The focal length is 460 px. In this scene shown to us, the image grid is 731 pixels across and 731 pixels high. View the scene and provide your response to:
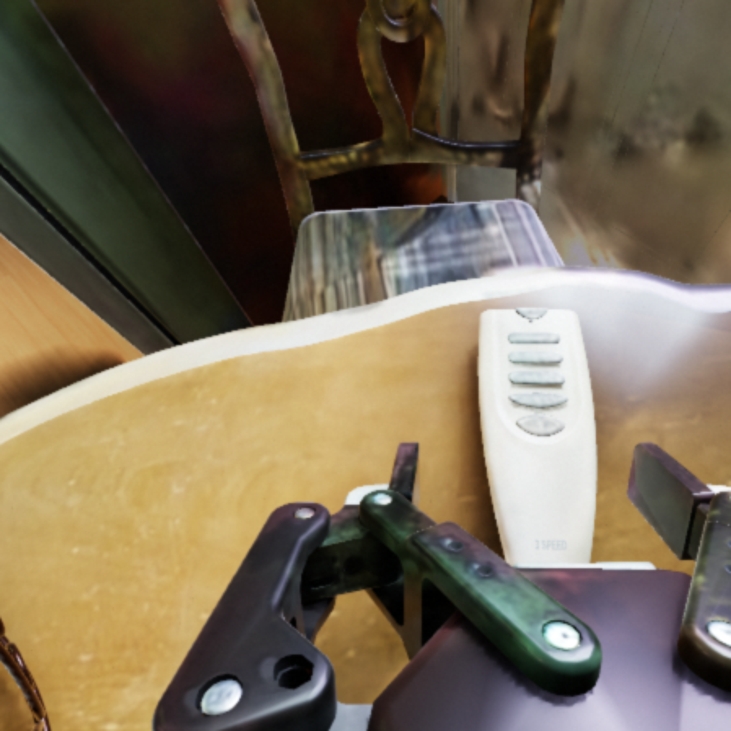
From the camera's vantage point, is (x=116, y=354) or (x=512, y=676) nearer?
(x=512, y=676)

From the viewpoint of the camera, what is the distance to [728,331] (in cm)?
21.1

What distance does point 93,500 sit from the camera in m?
0.23

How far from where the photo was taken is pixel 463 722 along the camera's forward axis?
0.06 m

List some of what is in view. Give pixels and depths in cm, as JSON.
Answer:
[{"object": "white remote control", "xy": [555, 503], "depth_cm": 16.3}, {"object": "chair", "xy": [466, 245], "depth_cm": 66.4}]

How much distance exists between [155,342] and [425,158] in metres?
0.68

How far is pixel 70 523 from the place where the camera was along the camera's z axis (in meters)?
0.23

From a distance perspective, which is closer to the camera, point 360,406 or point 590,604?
point 590,604

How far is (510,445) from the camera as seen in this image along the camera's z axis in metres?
0.18

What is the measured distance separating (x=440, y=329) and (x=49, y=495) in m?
0.20

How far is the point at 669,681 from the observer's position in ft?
0.19

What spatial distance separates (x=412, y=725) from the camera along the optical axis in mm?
58

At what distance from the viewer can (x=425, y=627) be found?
0.296 ft

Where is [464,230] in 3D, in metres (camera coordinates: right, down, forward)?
(0.158, -0.197, 0.682)

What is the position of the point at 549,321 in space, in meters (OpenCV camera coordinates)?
(0.090, -0.020, 0.208)

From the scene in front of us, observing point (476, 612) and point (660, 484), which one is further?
point (660, 484)

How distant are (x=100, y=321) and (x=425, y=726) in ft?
4.75

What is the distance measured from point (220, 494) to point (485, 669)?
17.5 centimetres
